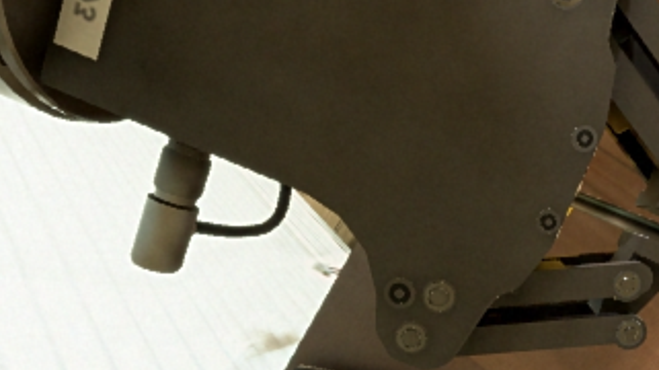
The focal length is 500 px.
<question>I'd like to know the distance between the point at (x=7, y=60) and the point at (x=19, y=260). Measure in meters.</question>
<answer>0.91</answer>
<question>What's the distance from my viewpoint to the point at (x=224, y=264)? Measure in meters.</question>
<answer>1.18</answer>
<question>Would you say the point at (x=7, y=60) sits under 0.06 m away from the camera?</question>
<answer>No.</answer>
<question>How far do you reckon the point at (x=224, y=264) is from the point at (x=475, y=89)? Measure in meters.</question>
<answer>1.12</answer>
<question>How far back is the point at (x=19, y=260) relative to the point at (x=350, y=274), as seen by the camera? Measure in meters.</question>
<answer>0.63</answer>
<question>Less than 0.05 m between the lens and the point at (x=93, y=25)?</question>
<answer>No.</answer>
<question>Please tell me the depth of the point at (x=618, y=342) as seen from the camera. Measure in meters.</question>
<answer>0.08</answer>
